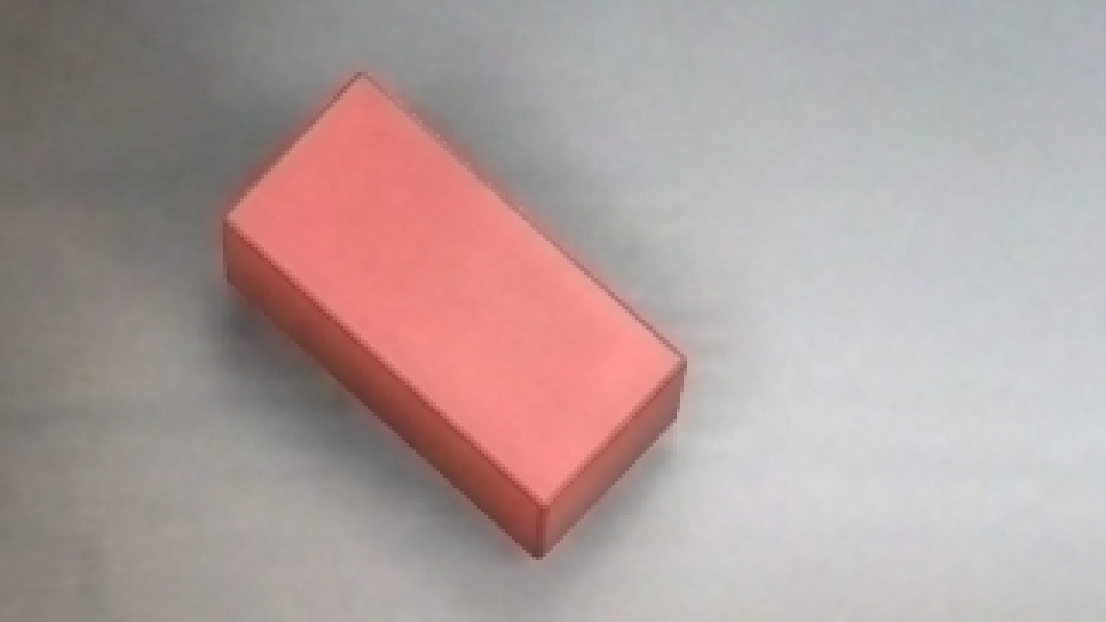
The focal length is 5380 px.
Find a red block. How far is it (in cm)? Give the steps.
Location: (510, 369)
Endpoints: (278, 157), (625, 471)
Span in the image = √((625 - 278)² + (471 - 157)²) = 468 px
True span ≈ 6.4 cm
Depth = focal length × true span / span in the image = 5380 × 6.4 / 468 = 73.6 cm
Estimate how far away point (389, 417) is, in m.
0.745
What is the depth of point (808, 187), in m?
0.756
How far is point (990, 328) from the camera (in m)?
0.750
